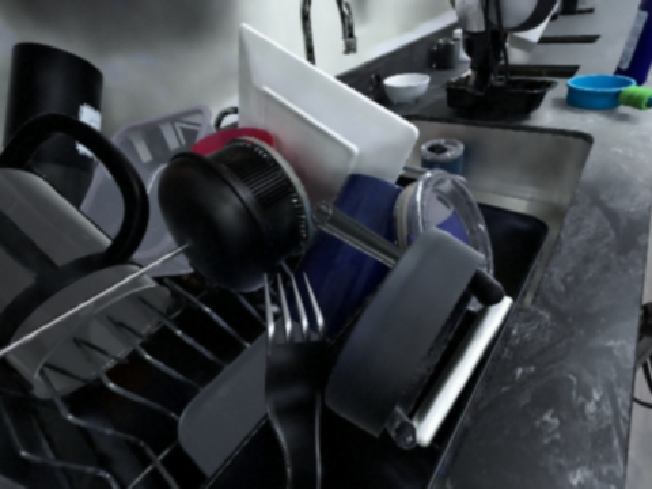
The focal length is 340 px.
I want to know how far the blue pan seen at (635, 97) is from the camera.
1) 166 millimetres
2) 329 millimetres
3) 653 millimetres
3
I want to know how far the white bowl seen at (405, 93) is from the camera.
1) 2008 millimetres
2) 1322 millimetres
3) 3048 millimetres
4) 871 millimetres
4
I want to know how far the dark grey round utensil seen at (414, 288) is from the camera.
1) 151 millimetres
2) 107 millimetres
2
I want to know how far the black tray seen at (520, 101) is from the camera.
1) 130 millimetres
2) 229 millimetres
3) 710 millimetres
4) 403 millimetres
3
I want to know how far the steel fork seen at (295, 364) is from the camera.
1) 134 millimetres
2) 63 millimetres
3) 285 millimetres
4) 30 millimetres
1
